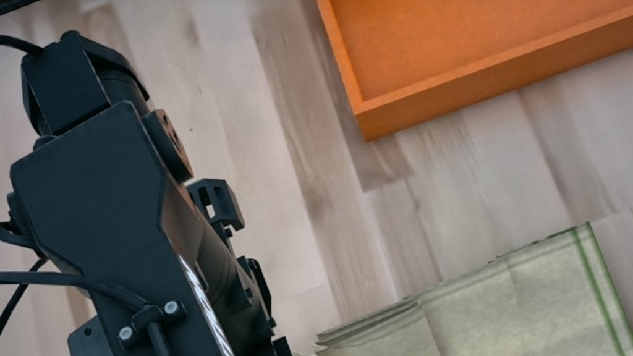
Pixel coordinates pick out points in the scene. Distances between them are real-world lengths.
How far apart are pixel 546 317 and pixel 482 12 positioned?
0.27 m

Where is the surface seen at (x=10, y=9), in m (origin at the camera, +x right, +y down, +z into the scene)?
(-0.264, -0.145, 1.098)

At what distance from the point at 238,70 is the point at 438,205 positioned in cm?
20.8

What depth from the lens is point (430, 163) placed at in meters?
0.94

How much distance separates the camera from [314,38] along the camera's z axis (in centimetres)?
101.2

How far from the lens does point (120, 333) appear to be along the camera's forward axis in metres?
0.49

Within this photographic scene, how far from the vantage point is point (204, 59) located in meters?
1.03

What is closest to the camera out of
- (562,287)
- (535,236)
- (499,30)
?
(562,287)

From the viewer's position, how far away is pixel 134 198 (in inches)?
20.75

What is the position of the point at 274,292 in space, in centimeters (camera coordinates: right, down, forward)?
(-3.1, 8.3, 91.9)

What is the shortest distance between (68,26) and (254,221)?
26.3cm

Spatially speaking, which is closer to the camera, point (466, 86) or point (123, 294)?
point (123, 294)

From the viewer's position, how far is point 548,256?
83.2cm

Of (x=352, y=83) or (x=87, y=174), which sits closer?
(x=87, y=174)

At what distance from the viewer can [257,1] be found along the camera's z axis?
1042 mm

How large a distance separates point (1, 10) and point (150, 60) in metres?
0.15

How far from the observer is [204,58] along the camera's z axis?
1.03 meters

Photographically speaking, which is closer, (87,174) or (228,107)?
(87,174)

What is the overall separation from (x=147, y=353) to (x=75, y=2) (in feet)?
2.15

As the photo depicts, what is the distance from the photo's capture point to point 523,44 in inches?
37.69

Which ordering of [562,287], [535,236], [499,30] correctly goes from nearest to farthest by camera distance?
[562,287] → [535,236] → [499,30]

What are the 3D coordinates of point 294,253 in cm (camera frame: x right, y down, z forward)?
(-1.6, 5.5, 92.9)

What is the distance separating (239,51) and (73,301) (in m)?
0.24
